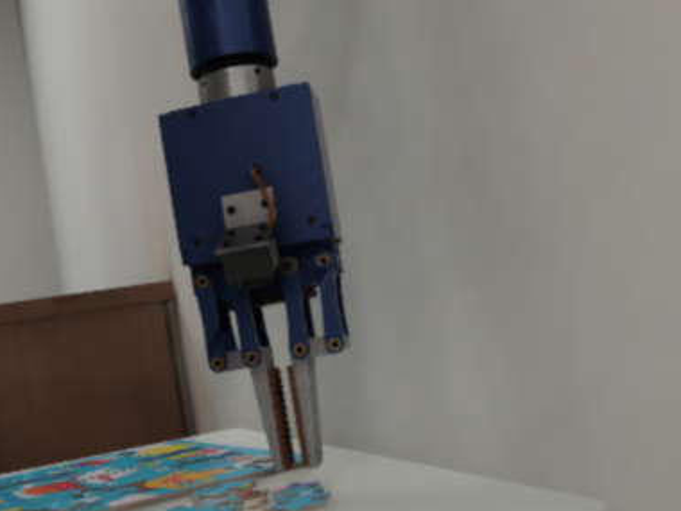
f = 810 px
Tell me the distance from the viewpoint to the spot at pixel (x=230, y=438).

~30.8 in.

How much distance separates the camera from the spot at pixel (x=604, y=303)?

~12.7 in.

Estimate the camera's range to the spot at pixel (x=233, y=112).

~16.6 in.

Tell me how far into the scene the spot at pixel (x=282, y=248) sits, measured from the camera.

~16.6 in.

